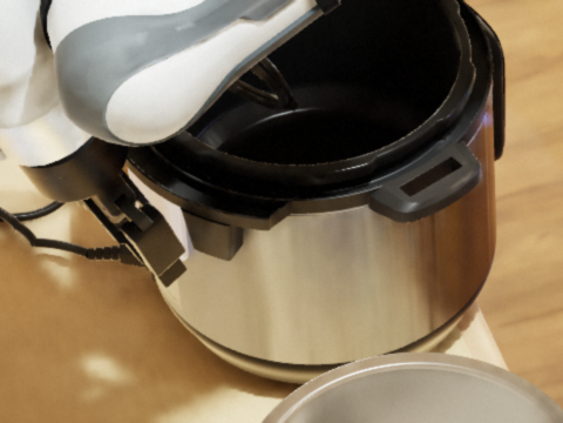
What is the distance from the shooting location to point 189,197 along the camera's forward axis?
1.862 meters

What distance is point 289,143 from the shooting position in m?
2.072

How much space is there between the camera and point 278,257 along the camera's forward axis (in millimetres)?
1883

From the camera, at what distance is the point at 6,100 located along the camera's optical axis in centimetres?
170.4

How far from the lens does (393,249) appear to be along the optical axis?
6.203 feet

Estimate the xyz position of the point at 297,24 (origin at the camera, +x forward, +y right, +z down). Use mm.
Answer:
(1621, 10, -117)

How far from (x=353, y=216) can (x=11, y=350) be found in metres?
0.353

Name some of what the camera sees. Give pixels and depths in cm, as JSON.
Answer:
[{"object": "black power cord", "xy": [0, 213], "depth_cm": 214.1}]

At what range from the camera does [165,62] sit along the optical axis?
5.243 ft

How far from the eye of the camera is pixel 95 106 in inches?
63.28

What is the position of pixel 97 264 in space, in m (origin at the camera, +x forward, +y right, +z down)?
(2.119, -0.149, 0.043)

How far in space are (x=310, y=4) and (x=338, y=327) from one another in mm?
384

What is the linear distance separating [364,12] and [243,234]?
249 millimetres

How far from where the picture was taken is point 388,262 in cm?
189.8

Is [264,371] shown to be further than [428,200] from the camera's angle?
Yes

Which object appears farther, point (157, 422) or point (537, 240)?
point (537, 240)

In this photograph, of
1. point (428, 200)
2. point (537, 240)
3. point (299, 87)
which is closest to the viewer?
point (428, 200)

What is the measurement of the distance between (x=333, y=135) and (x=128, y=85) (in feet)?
1.630
